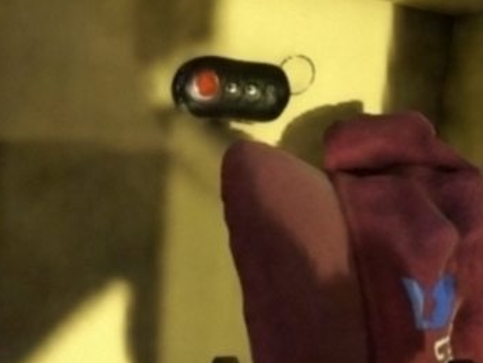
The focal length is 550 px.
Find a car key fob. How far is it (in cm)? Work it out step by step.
Pixel: (265, 88)
Opposite edges: (242, 60), (243, 123)
Size in the image = sqrt((243 - 242)**2 + (123 - 60)**2) = 63 px
Real size ~ 3.3 cm
Depth = focal length * real size / size in the image = 550 * 3.3 / 63 = 28.8 cm
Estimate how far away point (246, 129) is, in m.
0.318
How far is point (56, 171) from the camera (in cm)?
27.9
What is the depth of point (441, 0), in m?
0.331
